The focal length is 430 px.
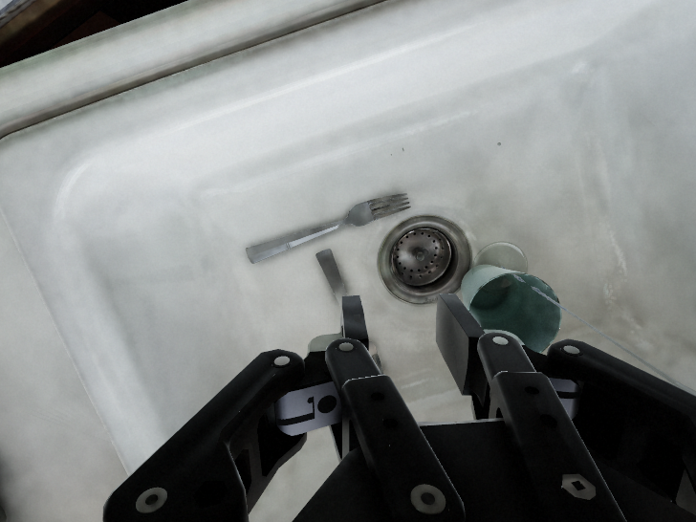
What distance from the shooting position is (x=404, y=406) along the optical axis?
91 millimetres

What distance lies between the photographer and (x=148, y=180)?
387 millimetres

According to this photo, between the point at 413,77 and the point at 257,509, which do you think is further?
the point at 257,509

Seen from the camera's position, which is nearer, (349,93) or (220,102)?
(220,102)

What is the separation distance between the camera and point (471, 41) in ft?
0.97

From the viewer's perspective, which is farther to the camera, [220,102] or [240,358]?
[240,358]

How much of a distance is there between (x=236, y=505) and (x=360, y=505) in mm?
22

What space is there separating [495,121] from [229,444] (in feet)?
1.59

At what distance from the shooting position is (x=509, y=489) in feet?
0.26

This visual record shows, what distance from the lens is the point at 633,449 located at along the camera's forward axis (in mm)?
106

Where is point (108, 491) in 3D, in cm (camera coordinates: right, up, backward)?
(-21.3, -20.6, -38.4)

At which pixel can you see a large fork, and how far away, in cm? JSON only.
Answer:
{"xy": [263, 251], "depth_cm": 51.6}

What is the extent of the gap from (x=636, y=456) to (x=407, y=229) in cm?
43.1

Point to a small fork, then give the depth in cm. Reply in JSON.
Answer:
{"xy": [333, 276], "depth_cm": 52.4}

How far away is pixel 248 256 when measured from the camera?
20.38 inches

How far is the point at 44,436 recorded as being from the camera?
372 mm

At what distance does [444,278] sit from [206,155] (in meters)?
0.33

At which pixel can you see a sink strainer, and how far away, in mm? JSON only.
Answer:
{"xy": [425, 247], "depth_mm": 565}

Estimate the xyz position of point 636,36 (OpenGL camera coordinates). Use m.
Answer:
(0.268, 0.209, -0.399)

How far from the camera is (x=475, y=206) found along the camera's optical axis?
0.51 meters
